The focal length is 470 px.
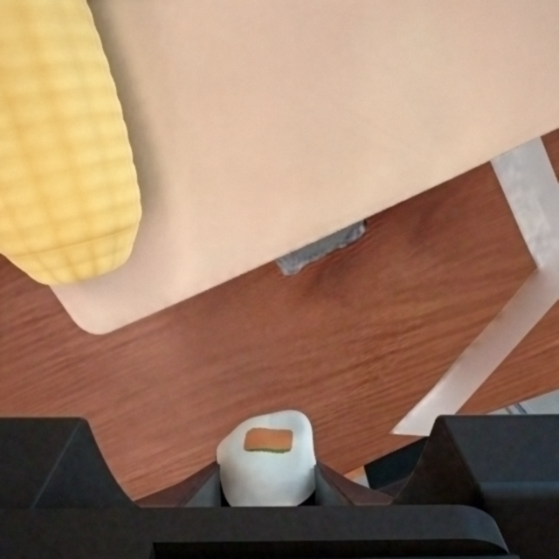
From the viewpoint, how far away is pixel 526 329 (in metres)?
0.252

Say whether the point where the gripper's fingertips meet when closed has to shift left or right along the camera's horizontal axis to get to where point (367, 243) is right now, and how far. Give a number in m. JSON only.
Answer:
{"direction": "right", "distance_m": 0.049}

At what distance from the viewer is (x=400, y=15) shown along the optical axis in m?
0.107

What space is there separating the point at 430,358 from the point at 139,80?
0.678ft

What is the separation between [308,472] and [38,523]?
11.3 centimetres

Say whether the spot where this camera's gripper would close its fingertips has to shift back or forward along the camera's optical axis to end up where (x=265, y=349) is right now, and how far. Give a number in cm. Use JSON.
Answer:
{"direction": "forward", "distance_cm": 9.7}

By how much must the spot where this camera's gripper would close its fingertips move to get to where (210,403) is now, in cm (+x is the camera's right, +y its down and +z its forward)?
(-3.3, 0.6, 10.7)

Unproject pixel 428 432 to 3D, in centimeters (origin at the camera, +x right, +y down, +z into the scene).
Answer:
(8.7, 8.9, 27.3)

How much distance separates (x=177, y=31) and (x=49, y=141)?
0.044 metres

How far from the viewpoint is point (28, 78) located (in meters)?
0.079

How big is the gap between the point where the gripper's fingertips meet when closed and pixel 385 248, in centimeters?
12.6

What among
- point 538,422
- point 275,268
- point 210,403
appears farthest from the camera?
point 210,403

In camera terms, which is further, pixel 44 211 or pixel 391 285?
pixel 391 285

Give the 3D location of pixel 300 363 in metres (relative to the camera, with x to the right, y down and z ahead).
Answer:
(0.012, 0.046, 0.255)

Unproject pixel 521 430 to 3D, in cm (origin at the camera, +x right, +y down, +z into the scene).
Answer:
(2.5, 1.5, 4.8)

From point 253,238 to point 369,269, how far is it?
0.410 ft

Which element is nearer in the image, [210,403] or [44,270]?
[44,270]

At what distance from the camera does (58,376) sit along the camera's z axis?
0.252 meters

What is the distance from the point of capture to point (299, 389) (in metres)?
0.260

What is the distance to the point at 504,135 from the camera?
116 millimetres

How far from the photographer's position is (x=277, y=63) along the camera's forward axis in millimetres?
109

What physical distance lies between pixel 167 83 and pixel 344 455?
0.766ft

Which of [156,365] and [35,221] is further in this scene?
[156,365]

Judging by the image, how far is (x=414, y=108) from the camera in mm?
114

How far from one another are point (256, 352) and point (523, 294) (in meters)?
0.144

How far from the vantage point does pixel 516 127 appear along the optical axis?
0.116 metres

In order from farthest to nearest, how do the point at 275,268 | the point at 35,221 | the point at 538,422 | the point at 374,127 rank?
the point at 275,268 → the point at 374,127 → the point at 35,221 → the point at 538,422
